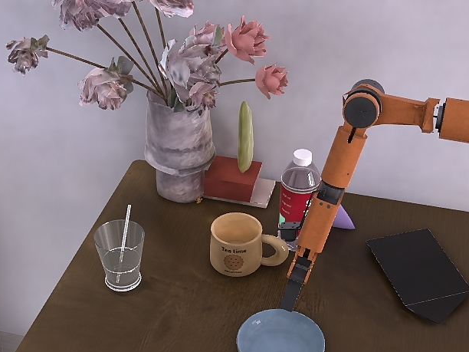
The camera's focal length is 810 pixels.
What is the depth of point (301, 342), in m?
1.290
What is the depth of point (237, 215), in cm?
144.3
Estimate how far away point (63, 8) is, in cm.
128.6
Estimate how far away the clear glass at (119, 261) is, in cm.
138.4
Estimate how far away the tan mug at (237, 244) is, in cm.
140.7
